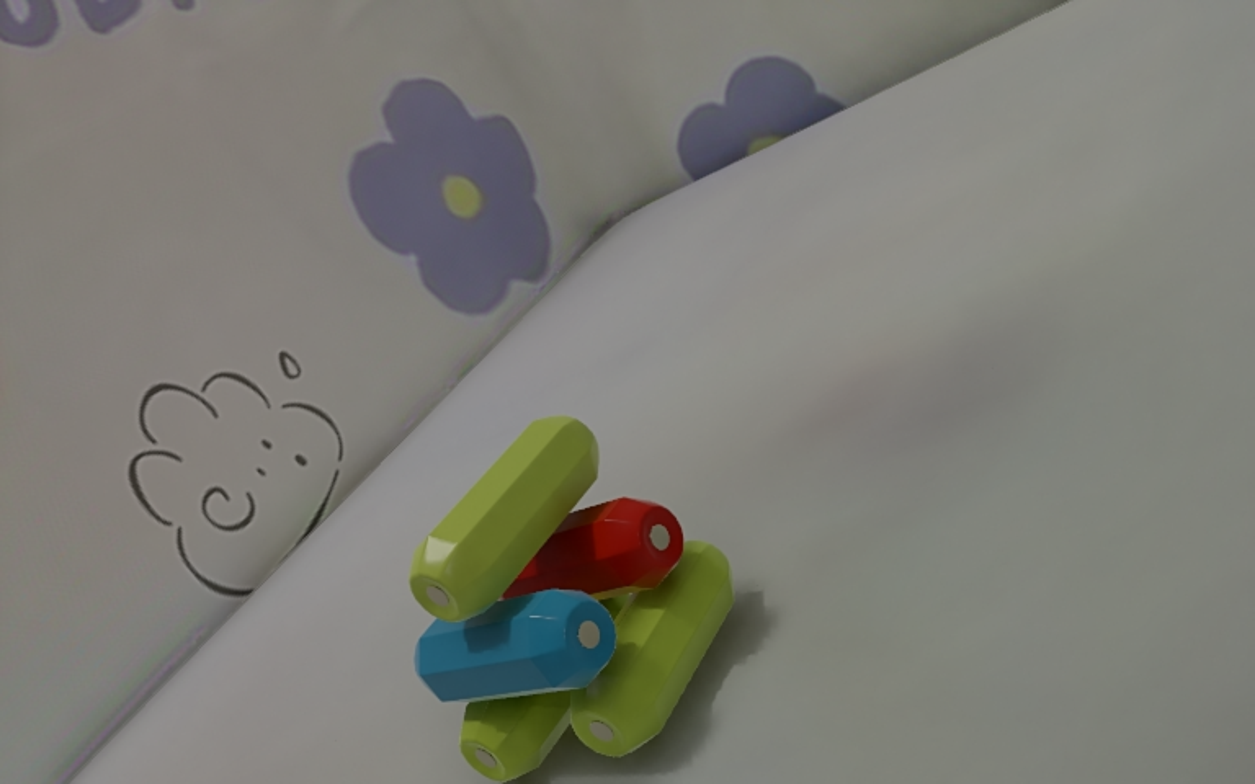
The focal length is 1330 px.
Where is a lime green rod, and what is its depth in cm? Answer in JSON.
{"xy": [481, 567], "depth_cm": 25.4}
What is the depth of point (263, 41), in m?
0.636
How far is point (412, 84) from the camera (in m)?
0.678
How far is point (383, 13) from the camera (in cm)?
68.1
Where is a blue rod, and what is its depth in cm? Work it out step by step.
Location: (531, 632)
Endpoints: (508, 597), (521, 695)
Apparent span = √((521 - 508)² + (695 - 597)²) = 99 px
True span ≈ 1.9 cm
Depth = focal length × true span / apparent span = 1330 × 1.9 / 99 = 25.5 cm
